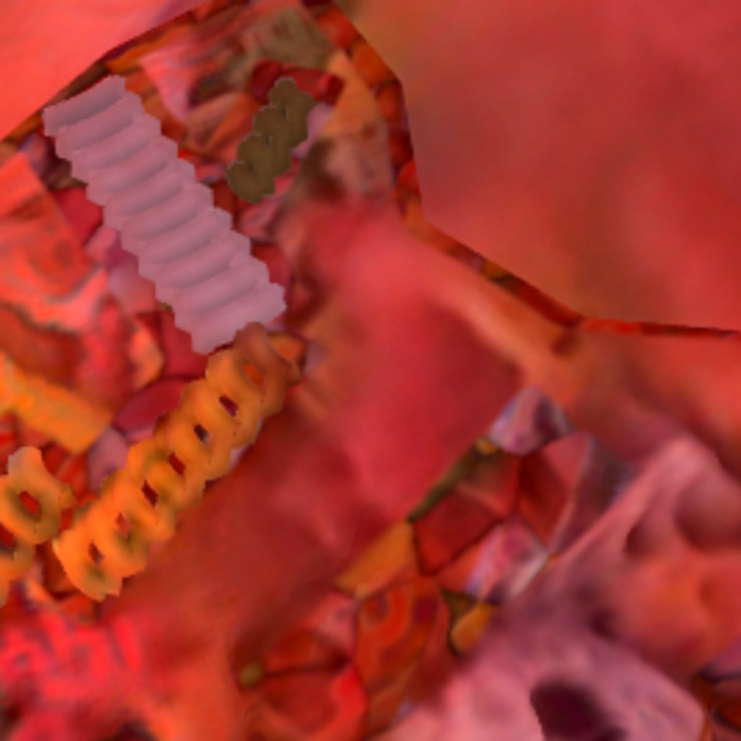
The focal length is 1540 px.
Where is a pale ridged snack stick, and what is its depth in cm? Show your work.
Location: (201, 303)
Edge pixels: (122, 240), (202, 183)
Apparent size = sqrt((202 - 122)^2 + (240 - 183)^2) = 98 px
Actual size: about 1.6 cm
Distance from the camera = focal length * actual size / apparent size = 1540 * 1.6 / 98 = 25.1 cm
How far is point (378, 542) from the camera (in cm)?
22.0
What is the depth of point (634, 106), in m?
0.212
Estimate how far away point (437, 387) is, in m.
0.227
